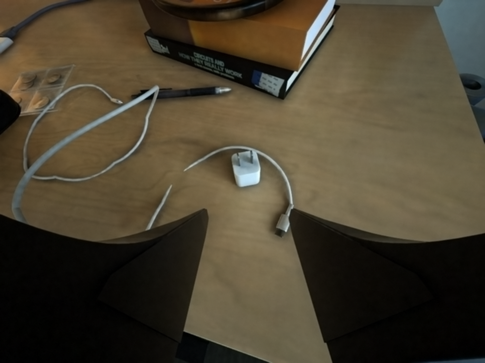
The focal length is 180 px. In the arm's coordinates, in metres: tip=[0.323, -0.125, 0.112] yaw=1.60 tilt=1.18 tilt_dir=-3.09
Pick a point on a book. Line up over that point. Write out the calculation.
Book: pixel (240, 73)
Where the gripper would land: (250, 226)
Error right in the image ≈ -0.008 m
Error up in the image ≈ 0.205 m
Image right, in the arm's axes = (cos(yaw), sin(yaw)) = (cos(1.60), sin(1.60)) = (-0.029, 1.000)
Image up, in the arm's axes = (-sin(yaw), cos(yaw)) = (-1.000, -0.029)
Move = error right * image right + error up * image up = -0.008 * (-0.029, 1.000) + 0.205 * (-1.000, -0.029) = (-0.205, -0.014) m
Goal = tip + move = (0.323, -0.125) + (-0.205, -0.014) = (0.118, -0.139) m
Length of the move = sqrt((-0.205)^2 + (-0.014)^2) = 0.205 m
Lined up before the move (within 0.02 m)? 0.205 >= 0.02, so no
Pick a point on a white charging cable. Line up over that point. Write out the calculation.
White charging cable: pixel (91, 125)
Where the gripper would land: (250, 226)
Error right in the image ≈ -0.097 m
Error up in the image ≈ 0.046 m
Image right, in the arm's axes = (cos(yaw), sin(yaw)) = (cos(1.60), sin(1.60)) = (-0.029, 1.000)
Image up, in the arm's axes = (-sin(yaw), cos(yaw)) = (-1.000, -0.029)
Move = error right * image right + error up * image up = -0.097 * (-0.029, 1.000) + 0.046 * (-1.000, -0.029) = (-0.043, -0.098) m
Goal = tip + move = (0.323, -0.125) + (-0.043, -0.098) = (0.280, -0.223) m
Length of the move = sqrt((-0.043)^2 + (-0.098)^2) = 0.107 m
Lined up before the move (within 0.02 m)? 0.107 >= 0.02, so no
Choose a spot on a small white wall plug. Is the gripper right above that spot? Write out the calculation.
Small white wall plug: pixel (245, 177)
Where the gripper would land: (250, 226)
Error right in the image ≈ -0.004 m
Error up in the image ≈ 0.043 m
Image right, in the arm's axes = (cos(yaw), sin(yaw)) = (cos(1.60), sin(1.60)) = (-0.029, 1.000)
Image up, in the arm's axes = (-sin(yaw), cos(yaw)) = (-1.000, -0.029)
Move = error right * image right + error up * image up = -0.004 * (-0.029, 1.000) + 0.043 * (-1.000, -0.029) = (-0.043, -0.005) m
Goal = tip + move = (0.323, -0.125) + (-0.043, -0.005) = (0.280, -0.130) m
Length of the move = sqrt((-0.043)^2 + (-0.005)^2) = 0.043 m
Lined up (within 0.02 m)? 0.043 >= 0.02, so no
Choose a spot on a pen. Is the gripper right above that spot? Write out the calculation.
Pen: pixel (182, 93)
Where the gripper would land: (250, 226)
Error right in the image ≈ -0.094 m
Error up in the image ≈ 0.187 m
Image right, in the arm's axes = (cos(yaw), sin(yaw)) = (cos(1.60), sin(1.60)) = (-0.029, 1.000)
Image up, in the arm's axes = (-sin(yaw), cos(yaw)) = (-1.000, -0.029)
Move = error right * image right + error up * image up = -0.094 * (-0.029, 1.000) + 0.187 * (-1.000, -0.029) = (-0.184, -0.099) m
Goal = tip + move = (0.323, -0.125) + (-0.184, -0.099) = (0.139, -0.224) m
Length of the move = sqrt((-0.184)^2 + (-0.099)^2) = 0.209 m
Lined up (within 0.02 m)? 0.209 >= 0.02, so no
